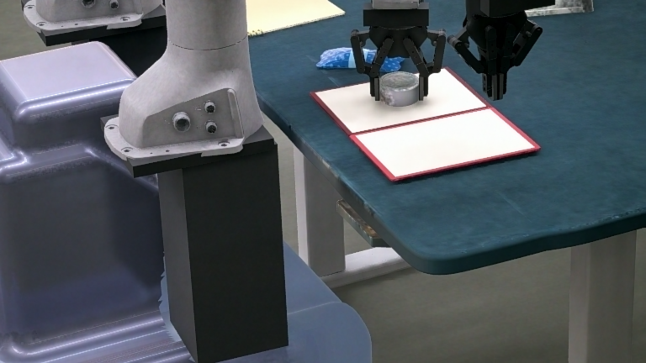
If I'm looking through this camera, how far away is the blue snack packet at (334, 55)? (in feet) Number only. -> 9.5
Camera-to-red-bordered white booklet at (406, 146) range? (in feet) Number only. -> 8.6
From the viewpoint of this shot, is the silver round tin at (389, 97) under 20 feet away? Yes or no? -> Yes.
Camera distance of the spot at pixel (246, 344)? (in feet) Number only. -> 9.2
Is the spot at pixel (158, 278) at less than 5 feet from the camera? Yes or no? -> No.
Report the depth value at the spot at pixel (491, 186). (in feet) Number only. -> 8.3
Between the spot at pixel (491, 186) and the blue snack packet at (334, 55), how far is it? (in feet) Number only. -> 1.5
